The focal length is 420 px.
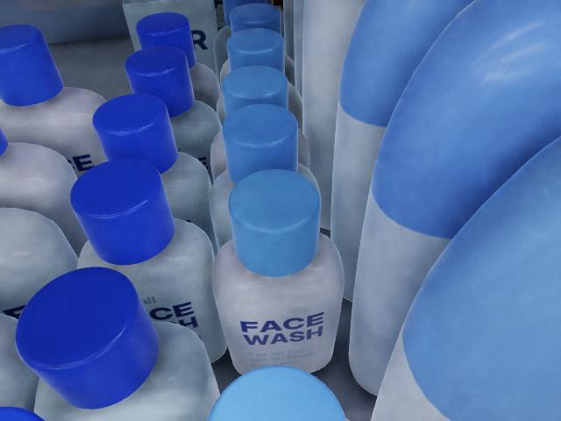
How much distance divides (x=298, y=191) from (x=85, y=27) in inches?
15.53

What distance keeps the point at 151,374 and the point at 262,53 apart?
0.456 ft

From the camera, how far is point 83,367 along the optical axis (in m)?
0.09

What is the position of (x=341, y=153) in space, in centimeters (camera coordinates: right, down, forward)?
(2.1, -2.0, 14.5)

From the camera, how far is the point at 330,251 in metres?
0.14

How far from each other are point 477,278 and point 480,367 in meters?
0.01

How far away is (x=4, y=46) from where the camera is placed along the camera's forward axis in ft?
0.52

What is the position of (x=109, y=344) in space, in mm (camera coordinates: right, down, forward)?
(-36, 28, 87)

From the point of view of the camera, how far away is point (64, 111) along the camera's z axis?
0.18 m

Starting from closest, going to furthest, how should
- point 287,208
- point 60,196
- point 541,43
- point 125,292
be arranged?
point 541,43, point 125,292, point 287,208, point 60,196

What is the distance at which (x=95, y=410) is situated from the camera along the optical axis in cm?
10.3

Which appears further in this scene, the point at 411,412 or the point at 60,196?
the point at 60,196

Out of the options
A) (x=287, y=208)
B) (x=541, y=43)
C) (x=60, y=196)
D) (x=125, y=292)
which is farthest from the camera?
(x=60, y=196)

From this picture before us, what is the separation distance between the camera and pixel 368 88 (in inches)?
4.78

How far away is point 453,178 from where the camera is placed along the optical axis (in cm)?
8.5

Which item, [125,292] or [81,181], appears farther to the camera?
[81,181]

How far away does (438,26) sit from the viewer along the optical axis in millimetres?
107

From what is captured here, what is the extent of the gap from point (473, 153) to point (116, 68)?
371mm

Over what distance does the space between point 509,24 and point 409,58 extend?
0.137 feet

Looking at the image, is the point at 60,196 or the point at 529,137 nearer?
the point at 529,137

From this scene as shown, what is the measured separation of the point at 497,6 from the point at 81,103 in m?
0.17

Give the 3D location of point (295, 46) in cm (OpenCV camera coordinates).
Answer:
(0.8, -8.3, 21.3)

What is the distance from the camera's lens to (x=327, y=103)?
6.95 inches
